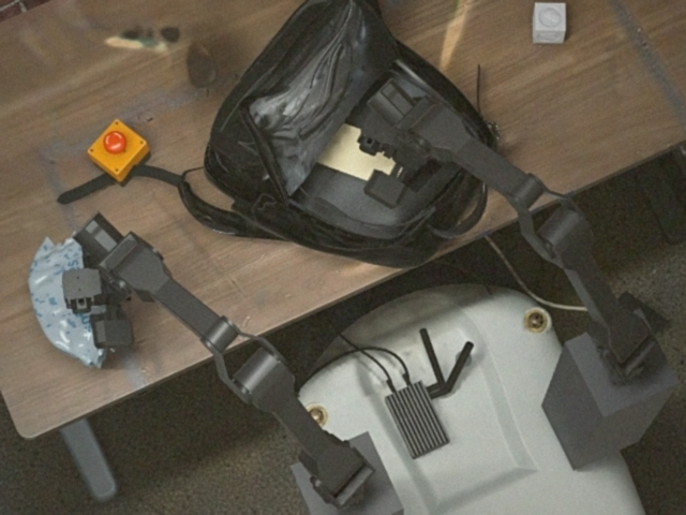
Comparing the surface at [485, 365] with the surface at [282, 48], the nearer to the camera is the surface at [282, 48].
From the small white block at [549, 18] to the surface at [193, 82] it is sixty-three centimetres.
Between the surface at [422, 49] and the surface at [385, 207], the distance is thirty-four centimetres.
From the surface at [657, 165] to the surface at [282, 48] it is one hundred thirty centimetres.
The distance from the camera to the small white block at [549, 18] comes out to two hundred eighty-five centimetres.
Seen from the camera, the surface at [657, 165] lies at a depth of three hundred sixty-nine centimetres.
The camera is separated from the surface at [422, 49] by two hundred ninety centimetres.
